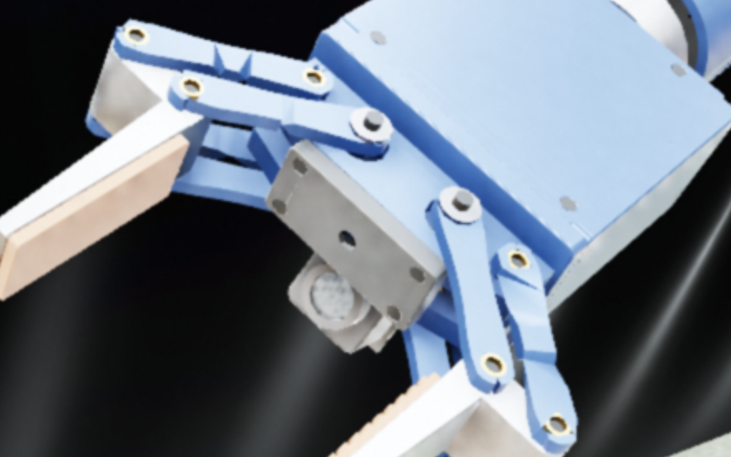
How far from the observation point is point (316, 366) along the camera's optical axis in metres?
1.325

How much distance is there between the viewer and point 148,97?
399mm

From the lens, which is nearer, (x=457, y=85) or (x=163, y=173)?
(x=163, y=173)

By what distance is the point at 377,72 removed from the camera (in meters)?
0.414

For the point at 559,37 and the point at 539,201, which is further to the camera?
the point at 559,37

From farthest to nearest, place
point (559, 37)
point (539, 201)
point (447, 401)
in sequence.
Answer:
point (559, 37) → point (539, 201) → point (447, 401)

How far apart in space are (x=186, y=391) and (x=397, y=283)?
857mm

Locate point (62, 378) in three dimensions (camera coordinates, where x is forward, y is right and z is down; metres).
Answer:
(1.171, -0.205, 0.101)

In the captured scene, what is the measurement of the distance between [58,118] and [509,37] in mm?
593

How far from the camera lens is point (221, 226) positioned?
1.112 meters

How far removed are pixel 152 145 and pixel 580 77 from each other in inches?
4.55

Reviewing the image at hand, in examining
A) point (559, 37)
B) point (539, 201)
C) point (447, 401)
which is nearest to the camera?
point (447, 401)

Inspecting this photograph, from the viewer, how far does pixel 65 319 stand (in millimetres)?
1118

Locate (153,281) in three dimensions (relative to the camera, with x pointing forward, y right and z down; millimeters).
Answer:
(1145, -140, 35)

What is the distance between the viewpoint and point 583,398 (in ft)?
5.127

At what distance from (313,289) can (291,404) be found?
3.002 ft

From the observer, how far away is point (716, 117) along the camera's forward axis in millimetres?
447

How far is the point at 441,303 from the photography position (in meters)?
0.408

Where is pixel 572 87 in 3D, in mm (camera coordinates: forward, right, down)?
(435, 51, -35)

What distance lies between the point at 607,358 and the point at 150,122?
3.812 ft

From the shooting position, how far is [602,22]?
45.5cm

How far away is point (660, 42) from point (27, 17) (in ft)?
1.822
